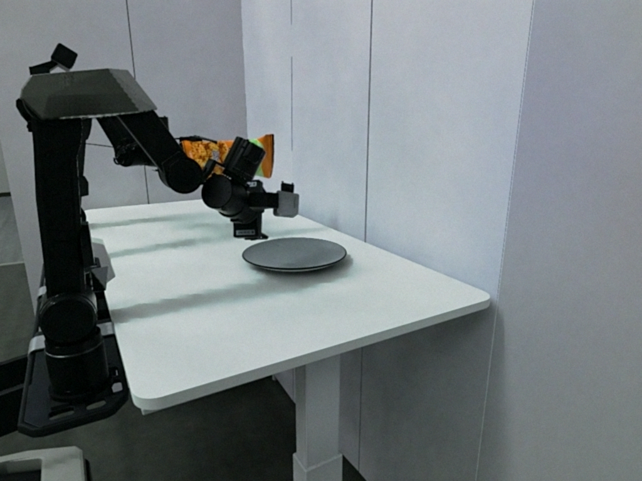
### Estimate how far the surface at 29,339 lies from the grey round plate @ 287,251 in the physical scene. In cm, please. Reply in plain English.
Somewhere around 184.1 centimetres.

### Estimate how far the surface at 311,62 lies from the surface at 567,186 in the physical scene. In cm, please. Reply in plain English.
Somewhere around 81.2 centimetres.

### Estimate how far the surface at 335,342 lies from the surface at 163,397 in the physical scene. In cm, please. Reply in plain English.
Somewhere around 23.2 centimetres.

